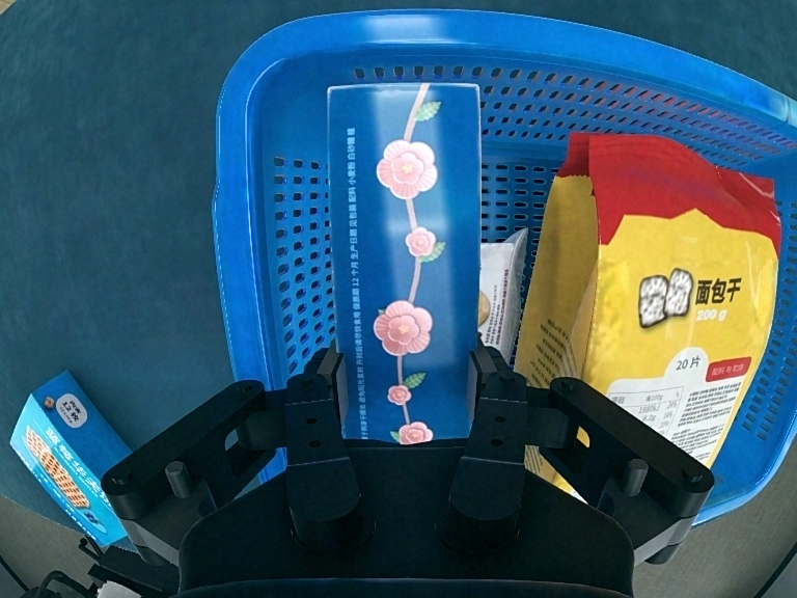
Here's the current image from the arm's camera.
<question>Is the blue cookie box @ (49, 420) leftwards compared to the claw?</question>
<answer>yes</answer>
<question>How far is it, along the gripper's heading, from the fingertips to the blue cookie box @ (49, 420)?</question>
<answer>~4.3 centimetres</answer>
